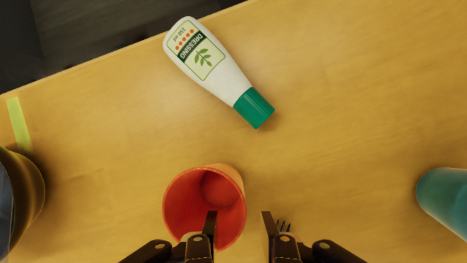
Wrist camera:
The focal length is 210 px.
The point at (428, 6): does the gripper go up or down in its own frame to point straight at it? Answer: Move up.
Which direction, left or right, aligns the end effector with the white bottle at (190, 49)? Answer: The answer is left.
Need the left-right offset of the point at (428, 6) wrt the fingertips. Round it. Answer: Best guess: 21 cm to the right.
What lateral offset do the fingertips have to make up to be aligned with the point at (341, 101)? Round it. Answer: Should be 12 cm to the right.
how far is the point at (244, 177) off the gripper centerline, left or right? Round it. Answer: Close to 1 cm to the right.
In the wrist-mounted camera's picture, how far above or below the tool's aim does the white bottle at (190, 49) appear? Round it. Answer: I'd say 16 cm up.
